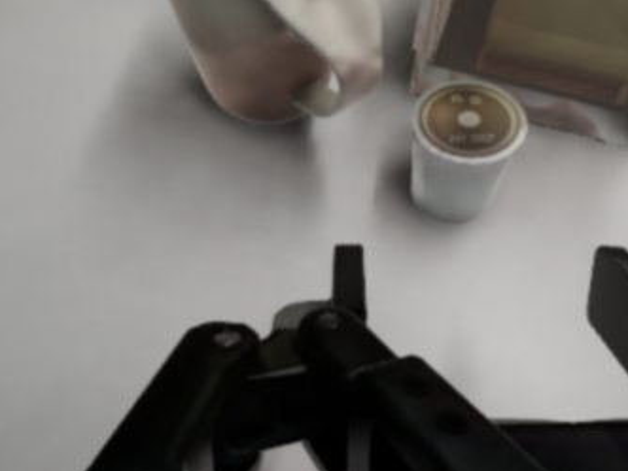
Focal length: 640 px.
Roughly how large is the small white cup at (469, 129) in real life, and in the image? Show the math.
Actual size: about 6.0 cm
Edge pixels: (469, 79), (469, 220)
Apparent size = 220 - 79 = 141 px
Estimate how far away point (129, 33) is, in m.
0.342
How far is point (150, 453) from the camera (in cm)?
8.5
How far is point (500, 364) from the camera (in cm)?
24.5
